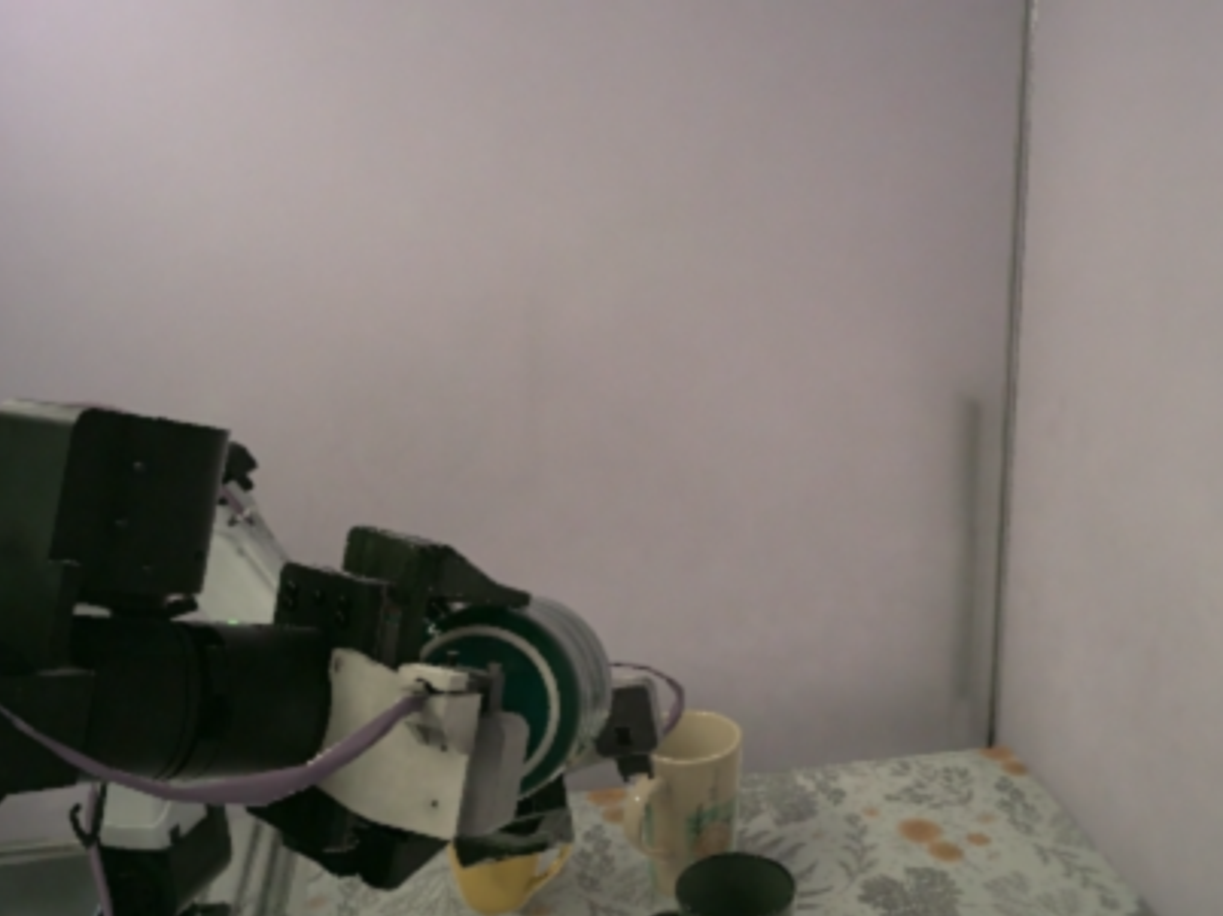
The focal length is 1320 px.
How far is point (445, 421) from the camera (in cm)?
119.0
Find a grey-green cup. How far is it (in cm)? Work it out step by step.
Location: (734, 902)
Edge pixels: (654, 912), (793, 912)
Size in pixels = 793 - 654 = 139 px
Actual size ≈ 10.3 cm
Distance from the camera = focal length · actual size / size in pixels = 1320 · 10.3 / 139 = 97.8 cm
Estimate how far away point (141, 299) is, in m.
1.112
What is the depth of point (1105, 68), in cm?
107.5
